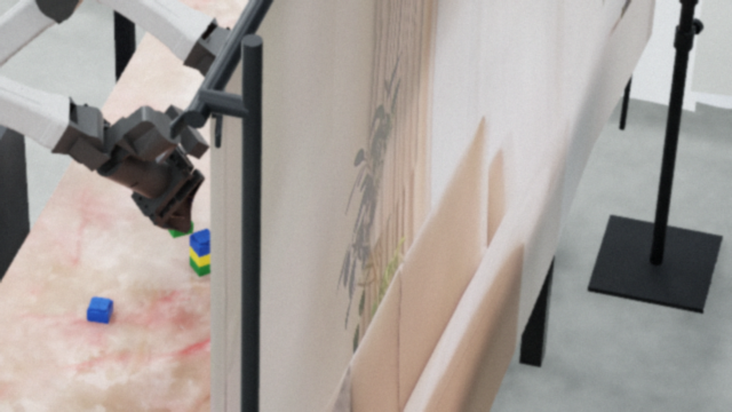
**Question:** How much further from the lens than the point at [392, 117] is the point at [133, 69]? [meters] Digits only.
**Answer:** 1.14

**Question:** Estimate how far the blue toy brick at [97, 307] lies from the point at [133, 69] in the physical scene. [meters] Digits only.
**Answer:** 0.60

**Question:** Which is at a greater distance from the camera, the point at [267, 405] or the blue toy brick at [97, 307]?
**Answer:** blue toy brick at [97, 307]

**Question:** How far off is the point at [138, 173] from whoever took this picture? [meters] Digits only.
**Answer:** 4.14

